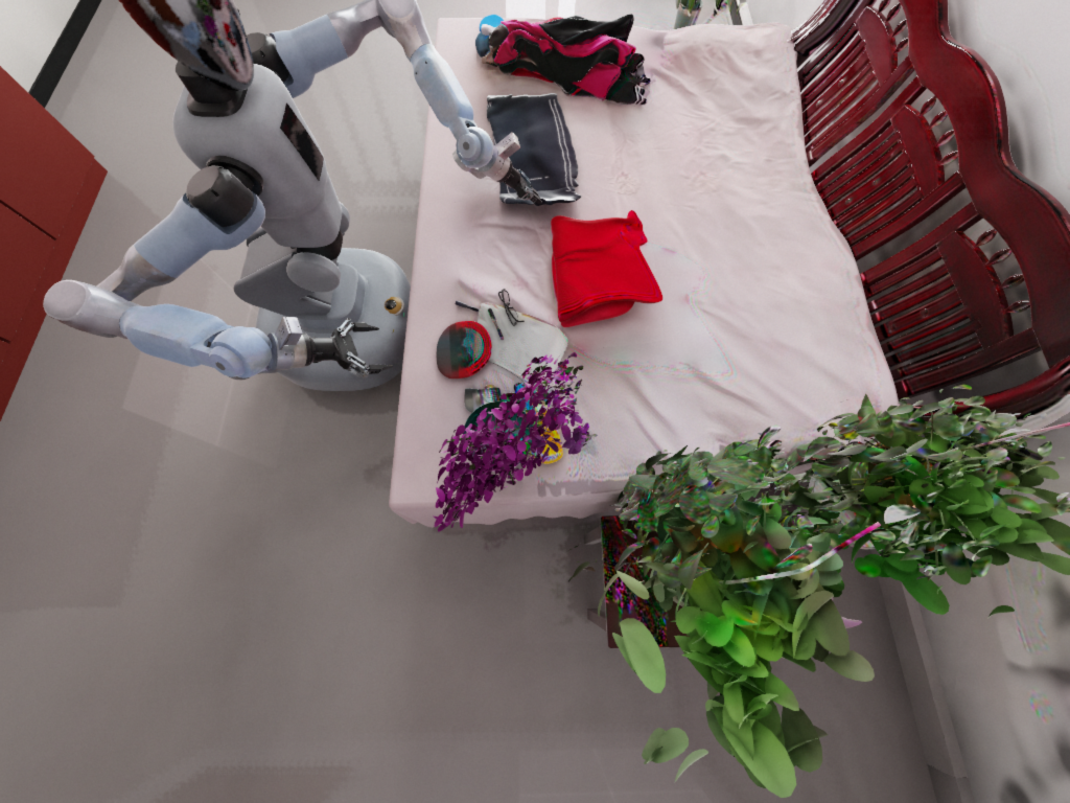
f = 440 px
### I need the width of the folded red garment. Answer in m. No need to be exact.
~0.29m

### Range to the folded red garment? Answer in m. No need to be exact.
~1.36m

### Looking at this photo, what's the depth of the bushy green houseplant at 760,586? Answer in m. No need to be exact.
~0.68m

